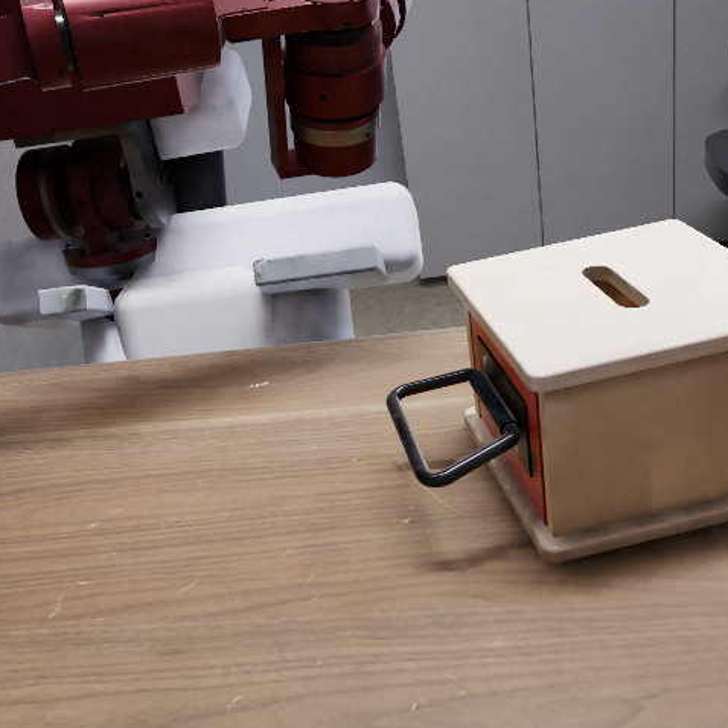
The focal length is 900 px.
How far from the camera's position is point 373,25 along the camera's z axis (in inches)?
24.77

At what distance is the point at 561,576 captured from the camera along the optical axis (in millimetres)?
462

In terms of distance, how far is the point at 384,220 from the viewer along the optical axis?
100.0 cm

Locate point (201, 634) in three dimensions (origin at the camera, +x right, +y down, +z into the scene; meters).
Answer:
(-0.083, 0.137, 0.461)

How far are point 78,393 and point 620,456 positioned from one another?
0.443m

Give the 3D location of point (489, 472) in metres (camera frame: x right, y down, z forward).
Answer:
(0.075, 0.065, 0.546)

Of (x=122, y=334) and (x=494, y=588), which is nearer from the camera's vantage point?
(x=494, y=588)

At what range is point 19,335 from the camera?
6.785 feet

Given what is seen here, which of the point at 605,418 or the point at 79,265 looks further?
the point at 79,265

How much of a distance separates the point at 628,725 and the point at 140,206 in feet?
2.511

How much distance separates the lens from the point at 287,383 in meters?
0.682

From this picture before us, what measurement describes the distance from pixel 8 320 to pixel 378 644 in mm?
782

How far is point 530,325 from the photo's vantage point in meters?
0.464

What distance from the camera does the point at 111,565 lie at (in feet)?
1.704

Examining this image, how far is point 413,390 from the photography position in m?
0.545

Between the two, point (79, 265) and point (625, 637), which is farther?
point (79, 265)

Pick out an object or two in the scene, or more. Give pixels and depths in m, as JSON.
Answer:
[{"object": "drawer", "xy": [491, 375], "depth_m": 0.520}, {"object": "light wooden box", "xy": [609, 381], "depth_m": 0.436}]

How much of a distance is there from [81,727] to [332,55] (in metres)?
0.439
